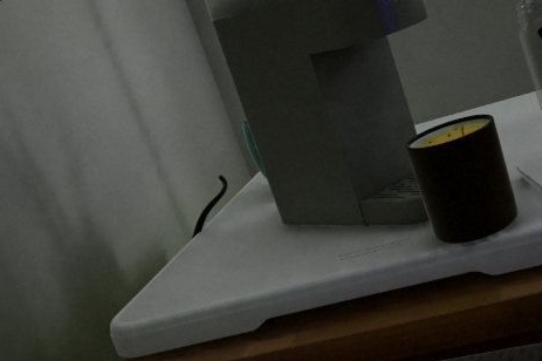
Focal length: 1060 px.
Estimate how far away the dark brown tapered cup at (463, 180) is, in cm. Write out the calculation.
Physical size: about 8.5 cm
Endpoints: (420, 194), (506, 167)
Apparent size = sqrt((506 - 420)^2 + (194 - 167)^2) = 90 px
Distance from the camera = focal length * physical size / apparent size = 1060 * 8.5 / 90 = 100.1 cm
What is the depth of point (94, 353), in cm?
147.5
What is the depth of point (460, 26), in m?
1.935
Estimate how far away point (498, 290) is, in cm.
99.1
